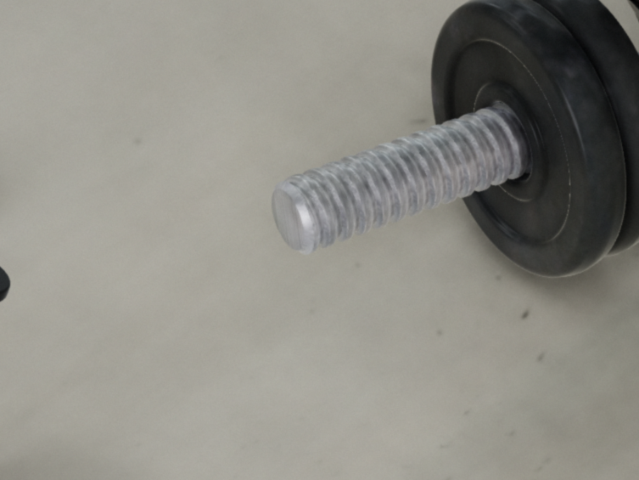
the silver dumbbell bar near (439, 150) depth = 80.7cm
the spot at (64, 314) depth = 85.3cm
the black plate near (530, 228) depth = 83.8cm
